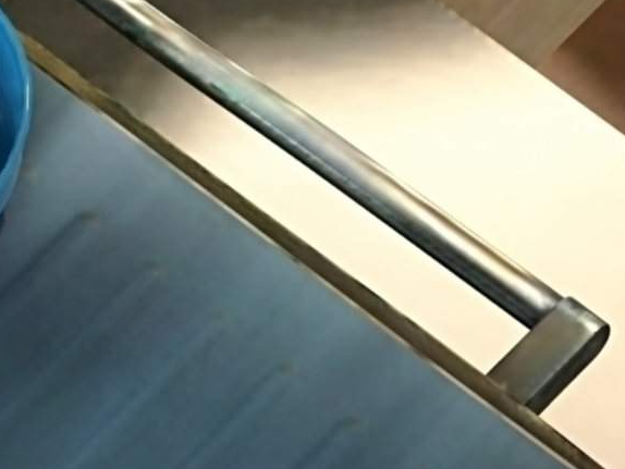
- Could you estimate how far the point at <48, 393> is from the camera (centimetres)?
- 105.7 centimeters.
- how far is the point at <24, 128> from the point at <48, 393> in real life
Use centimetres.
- 8.2 centimeters.
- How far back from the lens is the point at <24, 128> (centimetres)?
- 105.4 centimeters.
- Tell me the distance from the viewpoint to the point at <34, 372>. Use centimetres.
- 106.1 centimeters.
